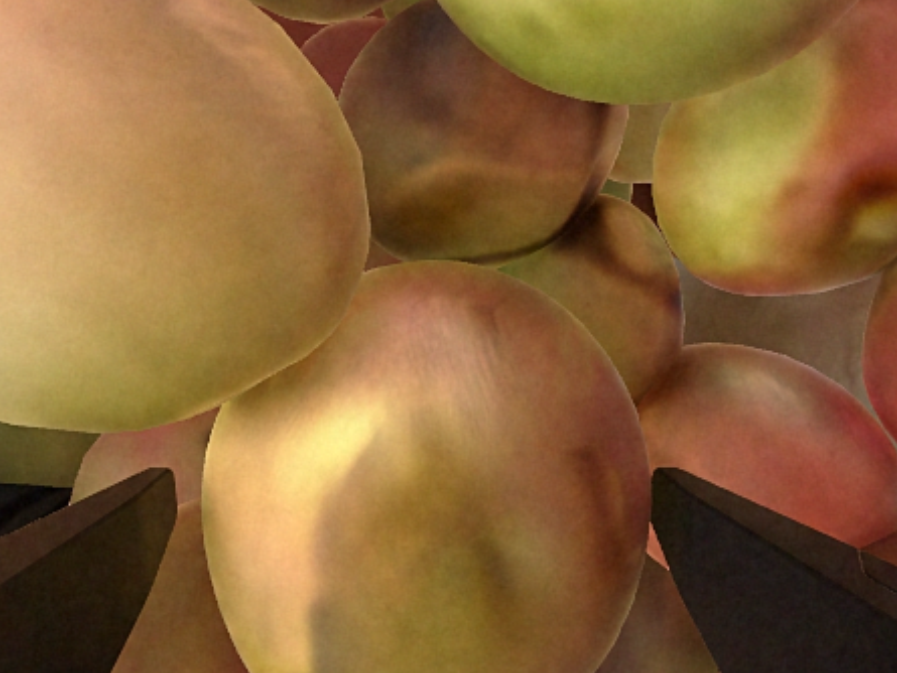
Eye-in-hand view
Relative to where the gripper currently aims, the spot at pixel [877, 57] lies 80 mm right and 77 mm up.
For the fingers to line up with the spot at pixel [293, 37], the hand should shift 47 mm left.
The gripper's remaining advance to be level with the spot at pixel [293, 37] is 170 mm.
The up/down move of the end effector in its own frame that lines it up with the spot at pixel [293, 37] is 107 mm up.
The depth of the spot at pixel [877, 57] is 106 mm.
